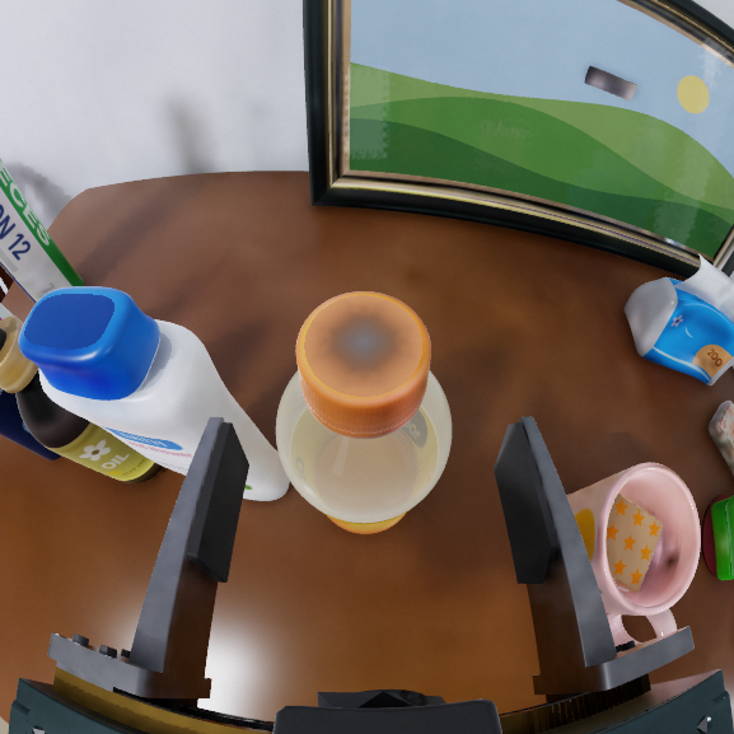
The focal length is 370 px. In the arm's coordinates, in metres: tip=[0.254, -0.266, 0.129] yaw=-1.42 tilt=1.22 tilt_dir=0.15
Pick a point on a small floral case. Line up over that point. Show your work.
Small floral case: at (727, 436)
Spot straight below the gripper: (367, 497)
Offset right in the image ≈ 0.396 m
Offset up in the image ≈ 0.027 m
Image right, in the arm's axes = (cos(yaw), sin(yaw)) = (cos(-1.42), sin(-1.42)) = (0.150, -0.989)
Image up, in the arm's axes = (-sin(yaw), cos(yaw)) = (0.989, 0.150)
Move = offset right · image right + offset up · image up = 0.396 · (0.150, -0.989) + 0.027 · (0.989, 0.150) = (0.086, -0.388) m
New position = tip + move = (0.254, -0.266) + (0.086, -0.388) = (0.340, -0.654) m
Length of the move = √(0.086² + (-0.388)²) = 0.397 m
Lined up before the move (within 0.02 m)? 0.397 ≥ 0.02, so no
